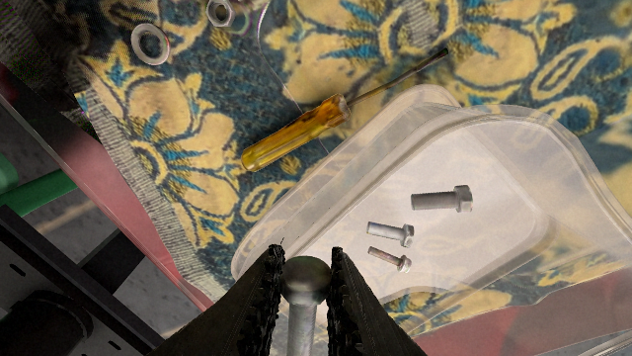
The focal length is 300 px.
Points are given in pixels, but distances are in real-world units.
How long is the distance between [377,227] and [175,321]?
5.026 feet

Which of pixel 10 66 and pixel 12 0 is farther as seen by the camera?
pixel 10 66

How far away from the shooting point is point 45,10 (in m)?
0.18

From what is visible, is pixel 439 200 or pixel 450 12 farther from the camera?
pixel 439 200

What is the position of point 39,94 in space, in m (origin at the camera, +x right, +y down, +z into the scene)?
(-0.203, -0.061, 0.220)

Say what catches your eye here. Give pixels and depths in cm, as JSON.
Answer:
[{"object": "flange bolt", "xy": [404, 264], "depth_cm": 23.2}, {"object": "yellow screwdriver", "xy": [258, 153], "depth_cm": 20.1}, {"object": "large ring washer", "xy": [146, 58], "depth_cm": 19.2}, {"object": "large hex bolt", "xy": [439, 201], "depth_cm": 20.7}]

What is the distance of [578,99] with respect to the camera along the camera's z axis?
19.4 cm

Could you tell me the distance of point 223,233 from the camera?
0.25m

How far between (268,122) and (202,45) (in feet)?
0.20

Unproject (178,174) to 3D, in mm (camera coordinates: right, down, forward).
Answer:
(-104, -3, 227)

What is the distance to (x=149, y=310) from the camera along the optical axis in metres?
1.39

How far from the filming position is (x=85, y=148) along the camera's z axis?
0.24 meters

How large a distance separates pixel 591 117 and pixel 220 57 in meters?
0.25

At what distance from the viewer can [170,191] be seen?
234mm

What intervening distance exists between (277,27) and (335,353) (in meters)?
0.18

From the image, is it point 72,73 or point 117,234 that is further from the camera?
point 117,234

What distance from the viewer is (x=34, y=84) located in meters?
0.22

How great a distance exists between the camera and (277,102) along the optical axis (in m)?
0.20
